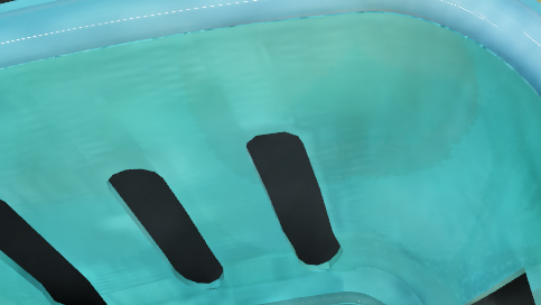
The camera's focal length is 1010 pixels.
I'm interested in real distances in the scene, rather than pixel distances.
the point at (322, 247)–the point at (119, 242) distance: 0.064 m
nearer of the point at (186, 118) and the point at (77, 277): The point at (186, 118)
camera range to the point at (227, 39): 0.161 m
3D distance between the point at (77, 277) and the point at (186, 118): 0.112 m
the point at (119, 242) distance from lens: 0.232 m
